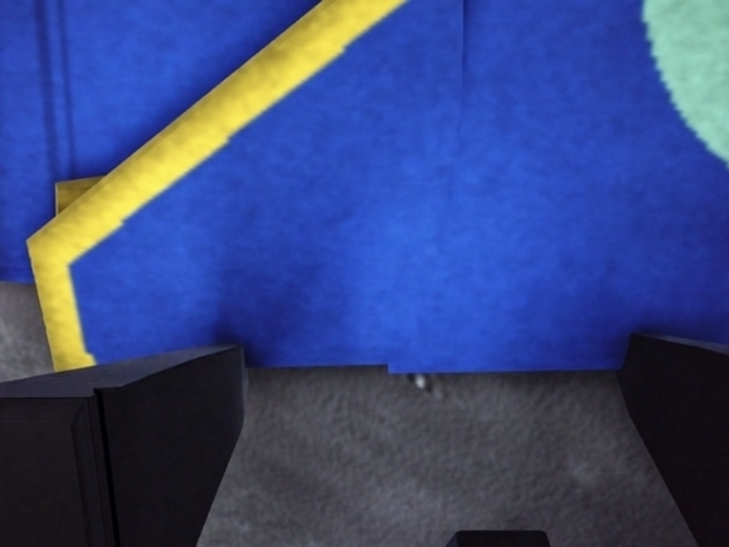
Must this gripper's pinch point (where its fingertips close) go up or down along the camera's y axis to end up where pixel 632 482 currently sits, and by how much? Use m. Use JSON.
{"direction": "down", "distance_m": 0.032}

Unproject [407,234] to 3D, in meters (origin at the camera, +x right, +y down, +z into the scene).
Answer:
(0.008, -0.007, 0.150)

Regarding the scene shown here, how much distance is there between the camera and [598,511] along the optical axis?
0.636 ft

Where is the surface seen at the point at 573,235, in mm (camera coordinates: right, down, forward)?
(39, -7, 151)

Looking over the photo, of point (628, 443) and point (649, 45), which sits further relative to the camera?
point (628, 443)

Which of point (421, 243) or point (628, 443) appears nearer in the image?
point (421, 243)

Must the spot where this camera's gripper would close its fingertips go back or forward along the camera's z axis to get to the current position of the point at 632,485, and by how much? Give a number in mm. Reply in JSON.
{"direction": "forward", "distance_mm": 22}

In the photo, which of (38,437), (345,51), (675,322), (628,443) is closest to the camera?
(38,437)

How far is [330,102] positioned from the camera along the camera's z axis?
0.140m

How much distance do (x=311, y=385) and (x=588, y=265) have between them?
6.6 centimetres

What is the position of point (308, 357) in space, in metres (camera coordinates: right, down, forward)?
(-0.011, 0.017, 0.163)

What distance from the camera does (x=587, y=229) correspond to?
0.151m

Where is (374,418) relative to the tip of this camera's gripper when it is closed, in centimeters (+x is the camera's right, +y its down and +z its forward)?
(-1.0, 1.6, 1.6)

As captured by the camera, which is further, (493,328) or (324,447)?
(324,447)

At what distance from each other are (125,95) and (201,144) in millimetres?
19

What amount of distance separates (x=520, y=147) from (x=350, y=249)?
0.036 metres

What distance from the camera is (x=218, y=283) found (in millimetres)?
155

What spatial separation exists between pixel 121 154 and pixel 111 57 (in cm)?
1.8

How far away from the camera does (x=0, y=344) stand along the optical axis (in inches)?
7.00

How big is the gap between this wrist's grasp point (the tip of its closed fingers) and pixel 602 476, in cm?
5.7

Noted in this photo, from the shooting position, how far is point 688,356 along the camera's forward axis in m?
0.134

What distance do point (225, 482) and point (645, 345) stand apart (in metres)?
0.100

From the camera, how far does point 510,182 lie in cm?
14.7

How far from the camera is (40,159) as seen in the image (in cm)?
15.4

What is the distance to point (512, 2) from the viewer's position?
0.136 metres

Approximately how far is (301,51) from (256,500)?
0.107m

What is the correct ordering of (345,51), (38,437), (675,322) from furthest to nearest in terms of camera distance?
1. (675,322)
2. (345,51)
3. (38,437)
